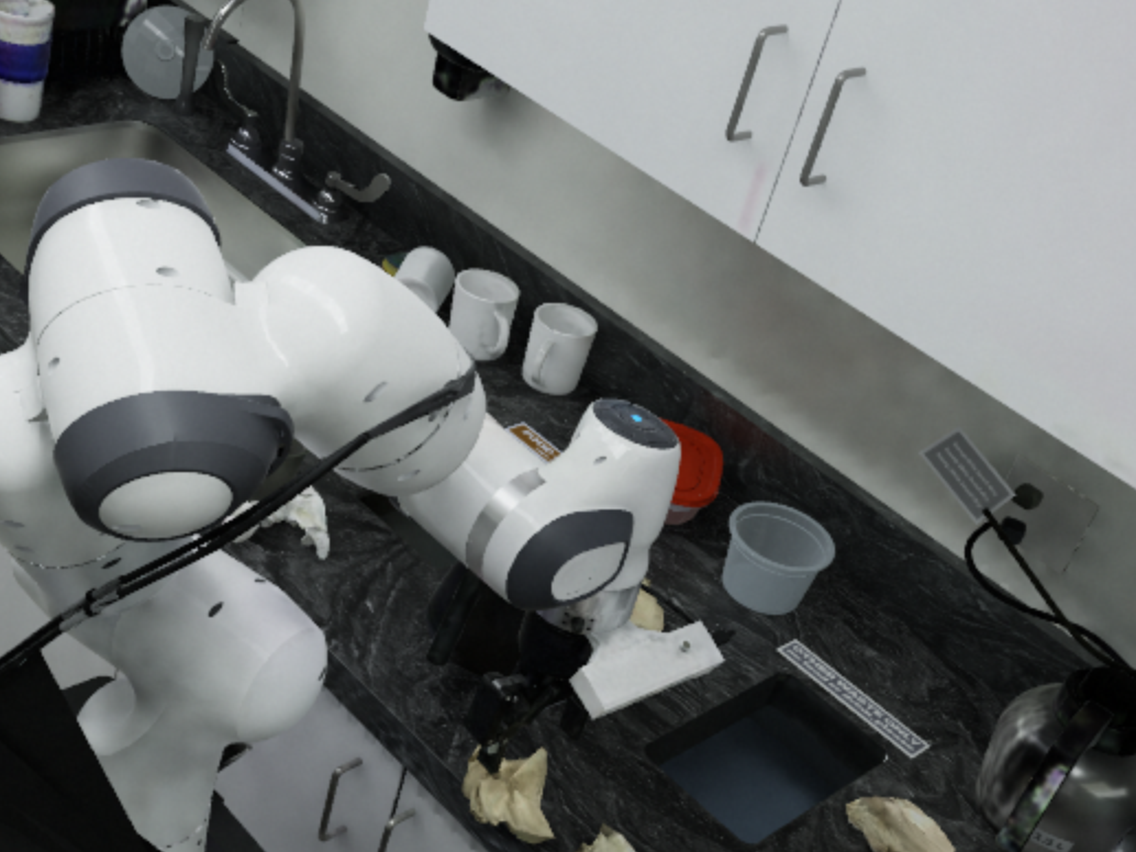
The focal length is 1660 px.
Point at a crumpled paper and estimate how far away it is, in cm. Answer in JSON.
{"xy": [519, 793], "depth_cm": 143.2}
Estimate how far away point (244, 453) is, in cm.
85.0
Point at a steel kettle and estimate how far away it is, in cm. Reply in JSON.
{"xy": [1036, 809], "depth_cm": 150.6}
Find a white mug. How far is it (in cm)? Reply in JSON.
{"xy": [480, 319], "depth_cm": 204.9}
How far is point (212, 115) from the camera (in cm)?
249.6
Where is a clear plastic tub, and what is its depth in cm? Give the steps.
Pixel: (767, 554)
Endpoints: (727, 553), (828, 566)
Span in pixels = sqrt((828 - 727)^2 + (566 - 553)^2) = 102 px
Actual span: about 10.8 cm
Distance from the camera = focal length * actual span / span in pixels = 1660 * 10.8 / 102 = 175.8 cm
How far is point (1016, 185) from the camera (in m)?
1.270
